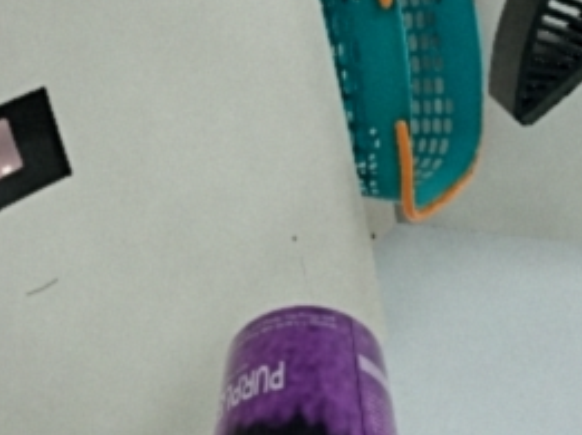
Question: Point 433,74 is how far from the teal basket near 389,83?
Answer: 241 millimetres.

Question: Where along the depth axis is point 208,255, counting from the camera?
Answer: 416 millimetres.

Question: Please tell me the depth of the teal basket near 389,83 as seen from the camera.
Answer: 533 millimetres.

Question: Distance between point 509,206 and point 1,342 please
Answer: 763 millimetres.

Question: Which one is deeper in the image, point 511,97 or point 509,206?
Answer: Point 509,206.

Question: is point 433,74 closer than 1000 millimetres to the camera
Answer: Yes.

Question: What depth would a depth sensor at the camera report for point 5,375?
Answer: 283 millimetres.

